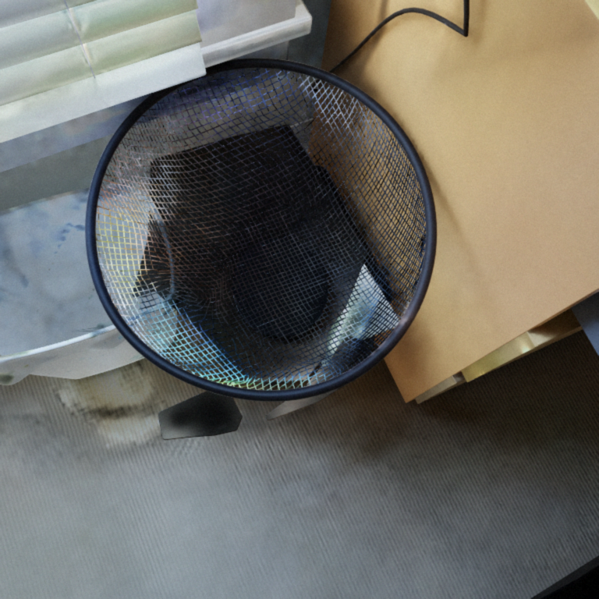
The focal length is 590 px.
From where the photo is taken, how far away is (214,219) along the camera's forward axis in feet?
2.601

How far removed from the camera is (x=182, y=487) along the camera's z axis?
0.953 metres

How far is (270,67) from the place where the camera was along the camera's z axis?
0.687 metres

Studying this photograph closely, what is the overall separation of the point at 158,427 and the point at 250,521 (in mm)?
215

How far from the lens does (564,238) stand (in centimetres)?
46.6

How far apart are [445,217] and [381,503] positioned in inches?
21.25

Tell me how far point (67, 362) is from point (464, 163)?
22.72 inches

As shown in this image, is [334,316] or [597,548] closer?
[334,316]

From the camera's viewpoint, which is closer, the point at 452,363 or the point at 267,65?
the point at 267,65

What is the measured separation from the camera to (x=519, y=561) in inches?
37.61

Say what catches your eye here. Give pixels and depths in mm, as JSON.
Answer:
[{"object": "wire basket", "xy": [264, 62], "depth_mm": 685}, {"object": "black cord", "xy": [466, 8], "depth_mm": 451}]

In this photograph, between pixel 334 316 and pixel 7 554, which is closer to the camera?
pixel 334 316

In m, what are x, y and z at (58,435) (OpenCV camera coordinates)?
(-0.394, 0.223, 0.963)

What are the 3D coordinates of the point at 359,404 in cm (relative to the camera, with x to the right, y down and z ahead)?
(10.4, 18.1, 101.6)

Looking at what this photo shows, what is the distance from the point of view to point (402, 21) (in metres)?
0.567

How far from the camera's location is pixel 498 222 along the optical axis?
0.544m

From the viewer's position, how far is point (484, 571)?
947 mm

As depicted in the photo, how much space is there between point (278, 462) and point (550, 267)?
24.20 inches
